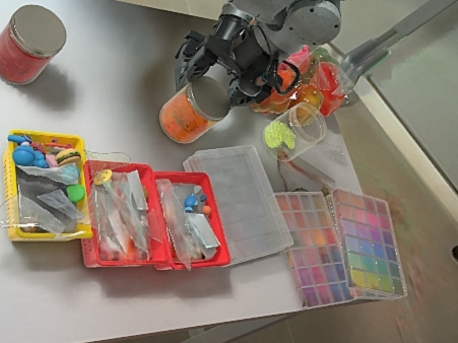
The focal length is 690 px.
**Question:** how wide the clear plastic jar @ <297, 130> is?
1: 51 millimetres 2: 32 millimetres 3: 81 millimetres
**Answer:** 3: 81 millimetres

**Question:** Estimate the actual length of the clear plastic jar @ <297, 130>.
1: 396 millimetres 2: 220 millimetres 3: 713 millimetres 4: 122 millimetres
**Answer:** 4: 122 millimetres

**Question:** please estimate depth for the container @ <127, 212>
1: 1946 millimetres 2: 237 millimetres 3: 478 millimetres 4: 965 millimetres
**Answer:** 4: 965 millimetres

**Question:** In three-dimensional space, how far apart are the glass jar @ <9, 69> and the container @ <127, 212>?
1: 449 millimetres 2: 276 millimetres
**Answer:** 2: 276 millimetres

